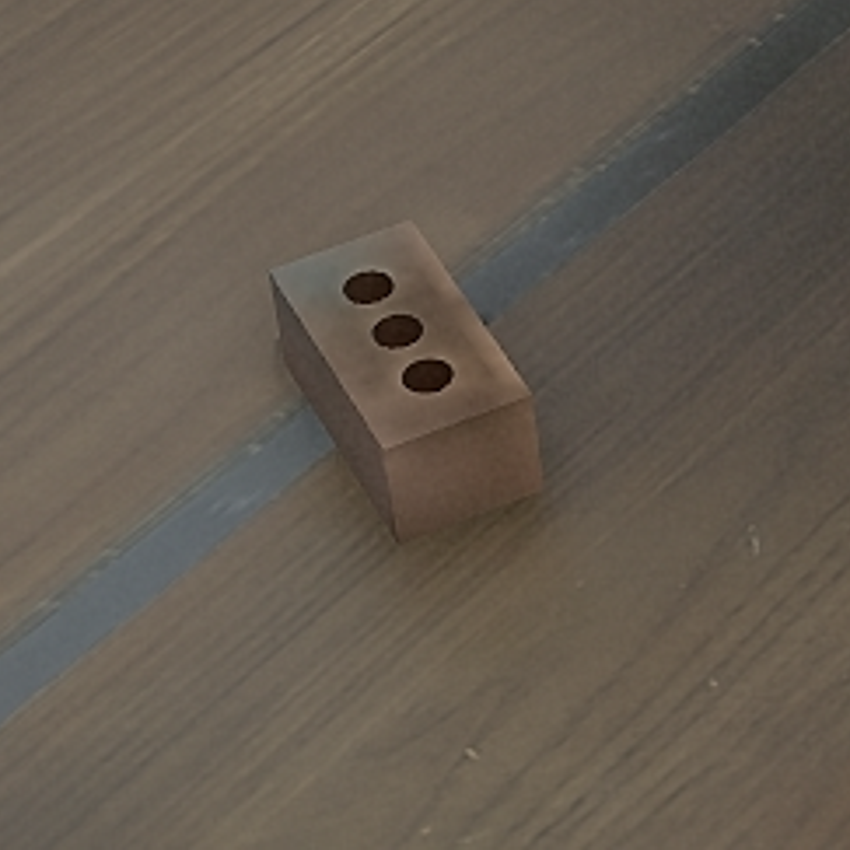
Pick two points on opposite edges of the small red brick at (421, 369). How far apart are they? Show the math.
Physical span: about 4.4 cm
Opposite edges: (326, 429), (486, 329)
Span in the image = sqrt((486 - 326)^2 + (429 - 329)^2) = 189 px
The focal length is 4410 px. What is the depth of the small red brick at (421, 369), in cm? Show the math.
Depth = focal length * physical span / span in the image = 4410 * 4.4 / 189 = 102.7 cm
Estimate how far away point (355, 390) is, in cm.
96.2
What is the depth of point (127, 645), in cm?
94.8
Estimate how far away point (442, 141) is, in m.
1.07
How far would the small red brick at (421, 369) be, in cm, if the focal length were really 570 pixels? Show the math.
Depth = focal length * physical span / span in the image = 570 * 4.4 / 189 = 13.3 cm
